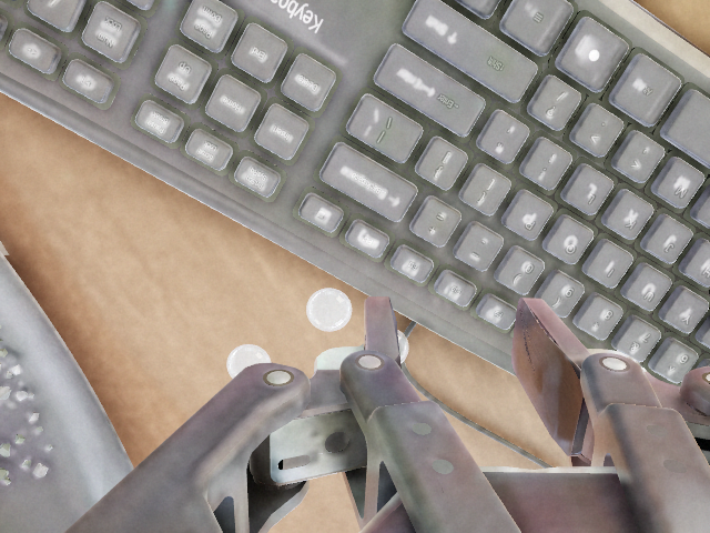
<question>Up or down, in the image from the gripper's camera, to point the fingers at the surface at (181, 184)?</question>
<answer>up</answer>
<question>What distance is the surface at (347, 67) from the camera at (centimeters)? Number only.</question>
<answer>21</answer>
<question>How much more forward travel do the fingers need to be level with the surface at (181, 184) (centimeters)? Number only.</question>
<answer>6</answer>
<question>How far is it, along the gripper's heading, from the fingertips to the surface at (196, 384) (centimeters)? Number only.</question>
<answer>8</answer>
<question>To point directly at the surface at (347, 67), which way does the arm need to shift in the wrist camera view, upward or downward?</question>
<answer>up</answer>
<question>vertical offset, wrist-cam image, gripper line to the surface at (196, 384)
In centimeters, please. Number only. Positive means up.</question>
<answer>-7</answer>
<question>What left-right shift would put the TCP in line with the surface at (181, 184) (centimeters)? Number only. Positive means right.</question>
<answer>-9</answer>
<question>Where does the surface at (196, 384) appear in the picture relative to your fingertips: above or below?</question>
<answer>below</answer>
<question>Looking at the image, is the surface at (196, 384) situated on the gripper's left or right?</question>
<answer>left</answer>
